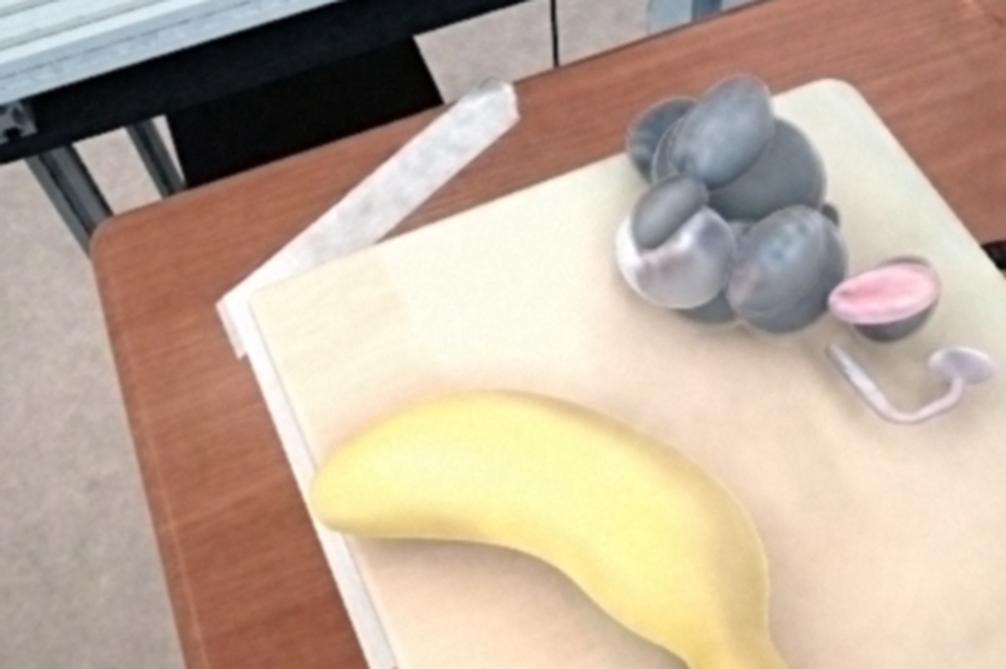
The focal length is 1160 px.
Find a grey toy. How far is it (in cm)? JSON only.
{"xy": [731, 256], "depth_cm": 22.0}
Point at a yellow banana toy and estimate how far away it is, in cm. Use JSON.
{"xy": [482, 460], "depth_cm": 20.4}
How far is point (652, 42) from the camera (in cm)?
42.9
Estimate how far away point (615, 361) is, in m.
0.244
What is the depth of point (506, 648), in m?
0.216
